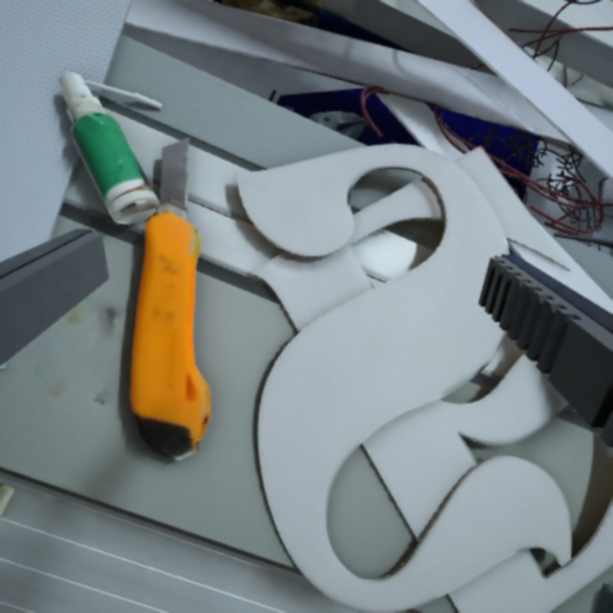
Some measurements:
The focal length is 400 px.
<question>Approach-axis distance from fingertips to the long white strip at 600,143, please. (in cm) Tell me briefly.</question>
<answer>Something like 25.8 cm.</answer>
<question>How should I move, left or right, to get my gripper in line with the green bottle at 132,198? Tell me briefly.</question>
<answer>Left, judging by the image.</answer>
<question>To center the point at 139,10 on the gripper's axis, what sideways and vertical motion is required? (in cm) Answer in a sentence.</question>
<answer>The alignment correction needed for the point at 139,10 in the end effector's frame is 16.0 cm to the left and 12.7 cm up.</answer>
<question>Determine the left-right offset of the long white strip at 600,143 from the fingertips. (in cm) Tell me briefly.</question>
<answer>Estimate: 23.8 cm to the right.</answer>
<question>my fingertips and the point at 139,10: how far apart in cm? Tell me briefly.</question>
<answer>roughly 42.8 cm</answer>
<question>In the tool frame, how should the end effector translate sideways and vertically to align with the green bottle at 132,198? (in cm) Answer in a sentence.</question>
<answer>Move 10.2 cm to the left and 1.0 cm down.</answer>
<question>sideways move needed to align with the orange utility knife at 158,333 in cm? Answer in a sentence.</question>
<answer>My estimate is 8.6 cm to the left.</answer>
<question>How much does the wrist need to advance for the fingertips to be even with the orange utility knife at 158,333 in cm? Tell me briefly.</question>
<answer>The orange utility knife at 158,333: 11.6 cm.</answer>
